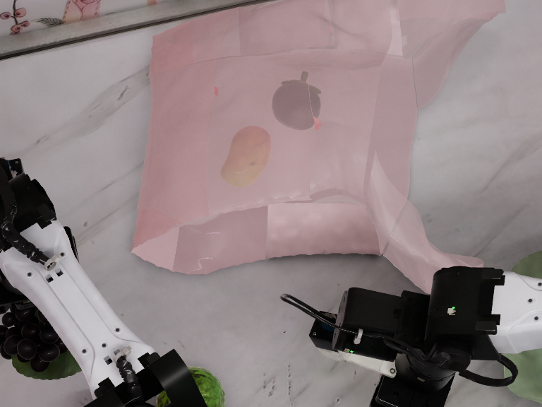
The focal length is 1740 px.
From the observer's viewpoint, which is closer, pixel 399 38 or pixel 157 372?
pixel 157 372

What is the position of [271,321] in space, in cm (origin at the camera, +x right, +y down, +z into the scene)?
(0.0, 13.2, 195.5)

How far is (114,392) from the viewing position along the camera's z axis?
4.663 feet

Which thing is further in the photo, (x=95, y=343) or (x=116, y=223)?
(x=116, y=223)

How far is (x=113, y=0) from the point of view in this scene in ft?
7.056

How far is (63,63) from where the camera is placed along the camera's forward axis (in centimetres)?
211.8

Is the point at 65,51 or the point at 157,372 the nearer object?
the point at 157,372

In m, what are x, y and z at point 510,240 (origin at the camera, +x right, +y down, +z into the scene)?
(0.274, 0.042, 1.989)

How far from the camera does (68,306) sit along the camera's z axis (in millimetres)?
1471

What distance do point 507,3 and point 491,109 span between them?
0.499 feet

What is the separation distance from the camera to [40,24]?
215.6 cm

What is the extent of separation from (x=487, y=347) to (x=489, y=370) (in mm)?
378

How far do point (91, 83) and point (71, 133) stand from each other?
72mm

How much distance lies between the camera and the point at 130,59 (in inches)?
83.36

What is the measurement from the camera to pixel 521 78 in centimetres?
208.6

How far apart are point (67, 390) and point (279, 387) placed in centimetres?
23.5

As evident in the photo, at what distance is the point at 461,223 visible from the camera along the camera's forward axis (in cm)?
200.1
